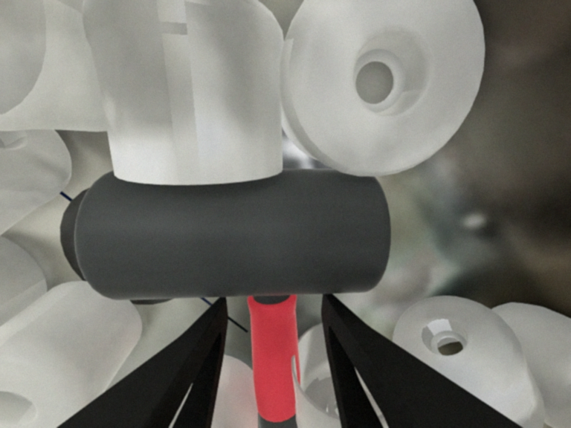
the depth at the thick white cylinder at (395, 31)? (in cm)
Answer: 6.2 cm.
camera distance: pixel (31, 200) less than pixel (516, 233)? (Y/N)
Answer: Y.
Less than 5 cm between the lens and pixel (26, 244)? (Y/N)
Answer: N.
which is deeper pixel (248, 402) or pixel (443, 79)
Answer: Pixel (248, 402).
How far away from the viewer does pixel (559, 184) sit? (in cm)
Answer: 8.2 cm.
